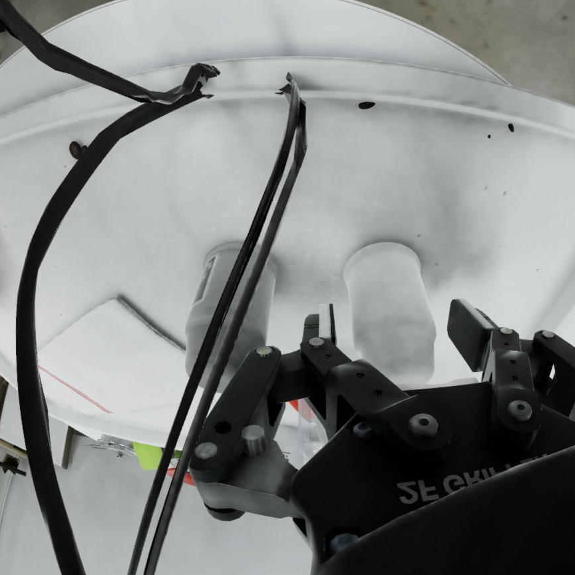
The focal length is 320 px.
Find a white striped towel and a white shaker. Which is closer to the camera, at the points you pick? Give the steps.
White striped towel: pixel (103, 342), depth ≈ 23.6 cm
White shaker: pixel (389, 308), depth ≈ 13.7 cm
Comparison: 13.7 < 23.6
Answer: white shaker
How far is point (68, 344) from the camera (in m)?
0.246
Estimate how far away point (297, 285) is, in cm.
19.1
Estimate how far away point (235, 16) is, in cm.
9.9
